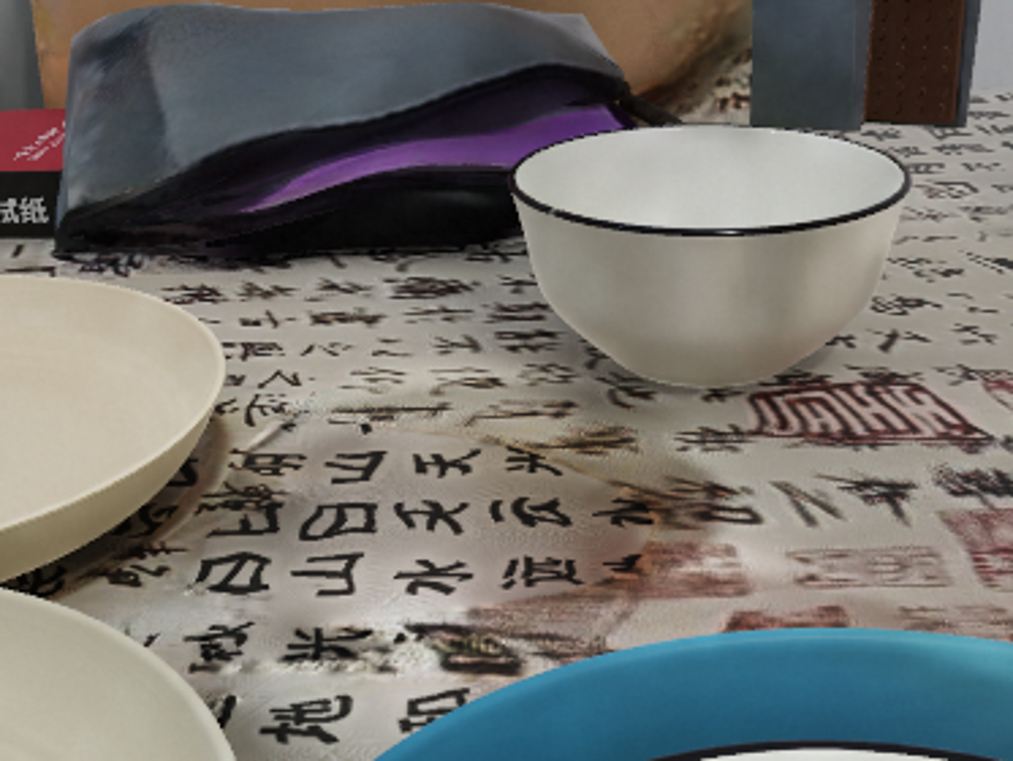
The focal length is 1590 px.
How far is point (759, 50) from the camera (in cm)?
31.6
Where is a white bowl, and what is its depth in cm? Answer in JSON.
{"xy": [734, 221], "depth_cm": 52.5}
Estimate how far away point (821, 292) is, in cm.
43.5
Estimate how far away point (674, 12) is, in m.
0.73
